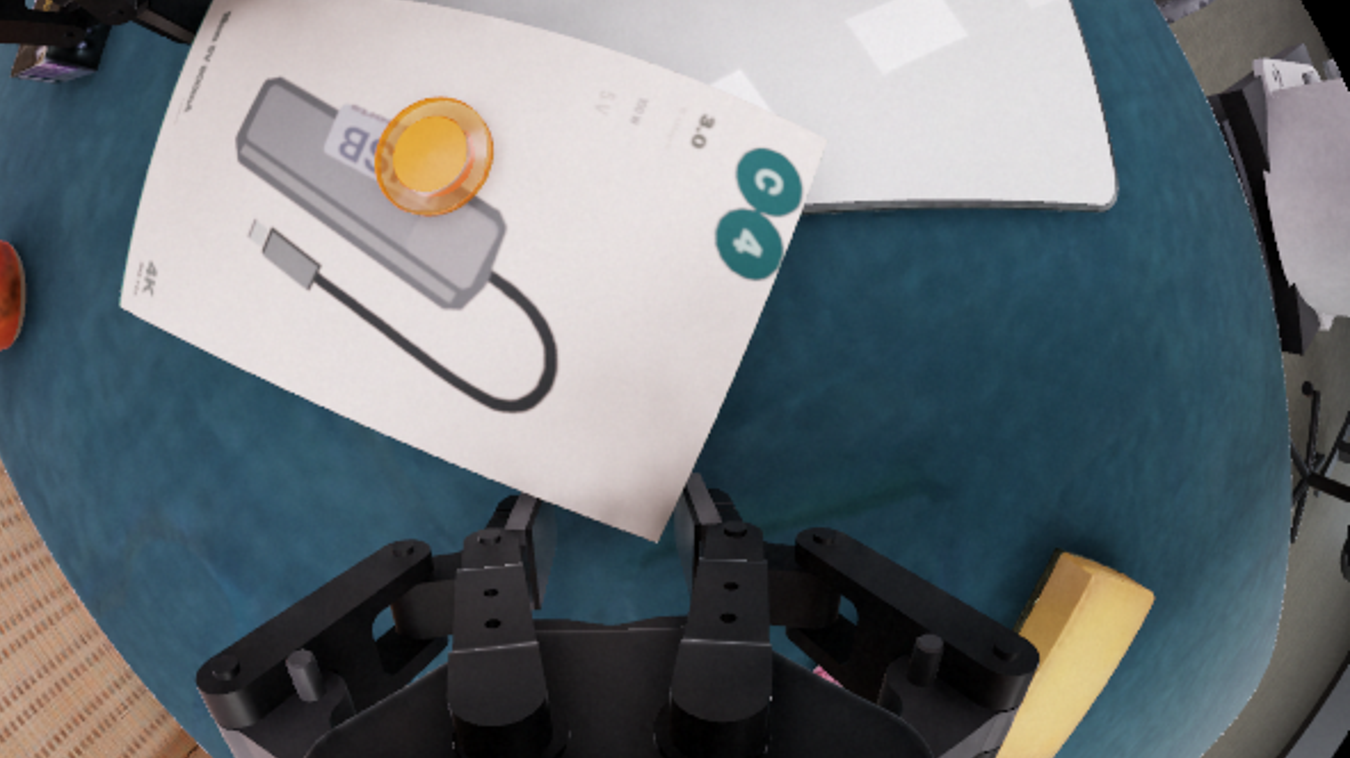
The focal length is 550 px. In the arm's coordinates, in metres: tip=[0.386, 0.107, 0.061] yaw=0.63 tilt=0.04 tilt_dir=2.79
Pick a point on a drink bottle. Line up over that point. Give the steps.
Drink bottle: pixel (1, 329)
Spot straight below the gripper: (617, 477)
Error right in the picture: about -0.333 m
Error up in the picture: about 0.083 m
Picture right, in the arm's axes = (cos(yaw), sin(yaw)) = (cos(0.63), sin(0.63)) = (0.808, 0.589)
Picture up, in the arm's axes = (-sin(yaw), cos(yaw)) = (-0.589, 0.808)
Move = error right * picture right + error up * picture up = -0.333 * (0.808, 0.589) + 0.083 * (-0.589, 0.808) = (-0.318, -0.129) m
New position = tip + move = (0.386, 0.107) + (-0.318, -0.129) = (0.068, -0.022) m
Length of the move = sqrt((-0.318)^2 + (-0.129)^2) = 0.343 m
Lined up to begin with (within 0.02 m)? 0.343 >= 0.02, so no
